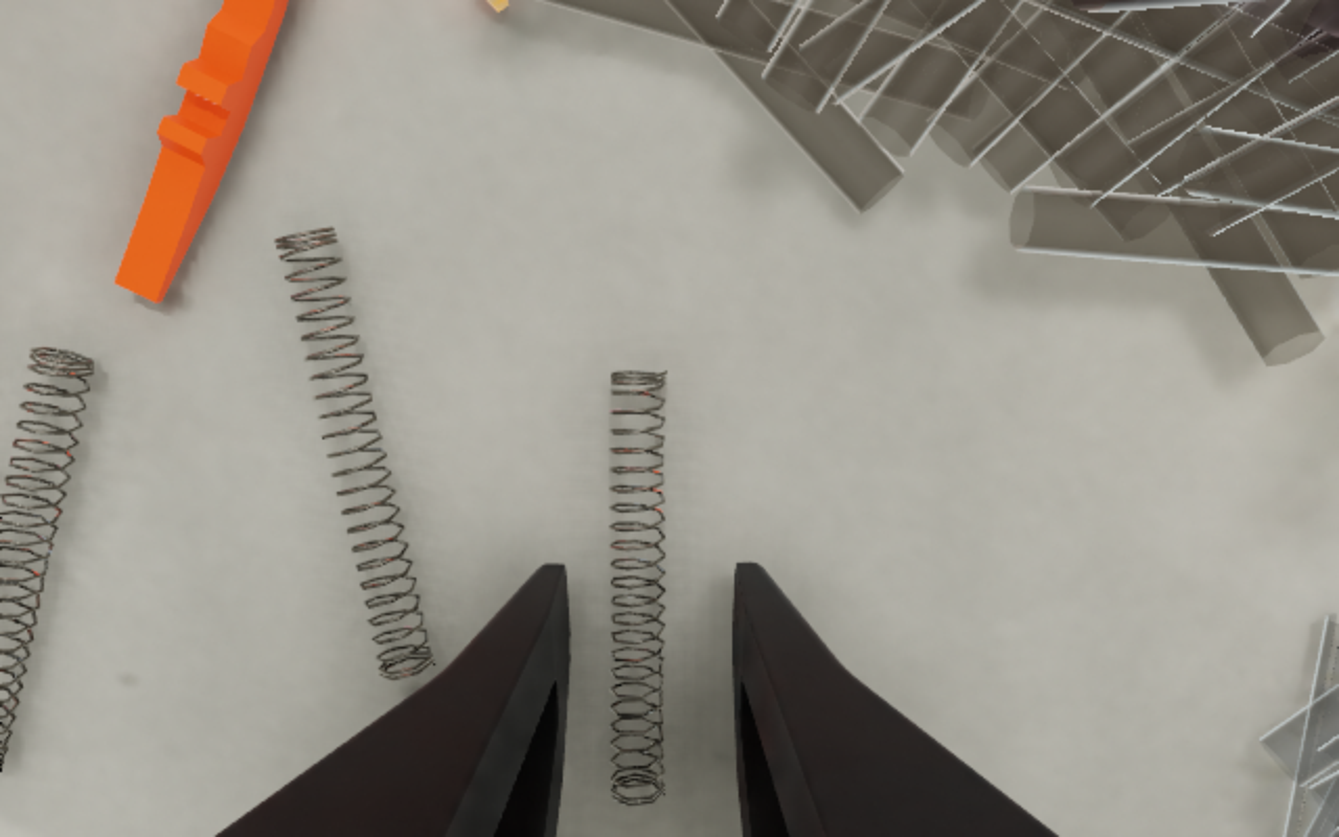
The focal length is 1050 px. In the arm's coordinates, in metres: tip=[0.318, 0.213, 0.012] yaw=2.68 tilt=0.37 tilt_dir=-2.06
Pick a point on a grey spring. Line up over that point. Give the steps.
Grey spring: at (647, 379)
Where the gripper would land: (651, 585)
Offset right in the picture ≈ 0.000 m
Offset up in the picture ≈ 0.028 m
Picture right, in the arm's axes = (cos(yaw), sin(yaw)) = (cos(2.68), sin(2.68)) = (-0.895, 0.445)
Picture up, in the arm's axes = (-sin(yaw), cos(yaw)) = (-0.445, -0.895)
Move = offset right × picture right + offset up × picture up = 0.000 × (-0.895, 0.445) + 0.028 × (-0.445, -0.895) = (-0.012, -0.025) m
Goal = tip + move = (0.318, 0.213) + (-0.012, -0.025) = (0.306, 0.188) m
Distance to move = √((-0.012)² + (-0.025)²) = 0.028 m
Lined up before moving (within 0.02 m)? 0.028 ≥ 0.02, so no
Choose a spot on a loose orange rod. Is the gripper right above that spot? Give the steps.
Loose orange rod: at (155, 252)
Where the gripper would land: (651, 585)
Offset right in the picture ≈ -0.059 m
Offset up in the picture ≈ 0.043 m
Picture right, in the arm's axes = (cos(yaw), sin(yaw)) = (cos(2.68), sin(2.68)) = (-0.895, 0.445)
Picture up, in the arm's axes = (-sin(yaw), cos(yaw)) = (-0.445, -0.895)
Move = offset right × picture right + offset up × picture up = -0.059 × (-0.895, 0.445) + 0.043 × (-0.445, -0.895) = (0.034, -0.065) m
Goal = tip + move = (0.318, 0.213) + (0.034, -0.065) = (0.352, 0.148) m
Distance to move = √(0.034² + (-0.065)²) = 0.073 m
Lined up (within 0.02 m)? 0.073 ≥ 0.02, so no
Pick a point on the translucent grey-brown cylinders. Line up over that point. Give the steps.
Translucent grey-brown cylinders: at (1252, 174)
Where the gripper would land: (651, 585)
Offset right in the picture ≈ 0.065 m
Offset up in the picture ≈ 0.052 m
Picture right, in the arm's axes = (cos(yaw), sin(yaw)) = (cos(2.68), sin(2.68)) = (-0.895, 0.445)
Picture up, in the arm's axes = (-sin(yaw), cos(yaw)) = (-0.445, -0.895)
Move = offset right × picture right + offset up × picture up = 0.065 × (-0.895, 0.445) + 0.052 × (-0.445, -0.895) = (-0.081, -0.018) m
Goal = tip + move = (0.318, 0.213) + (-0.081, -0.018) = (0.237, 0.195) m
Distance to move = √((-0.081)² + (-0.018)²) = 0.083 m
Lined up before moving (within 0.02 m)? 0.083 ≥ 0.02, so no
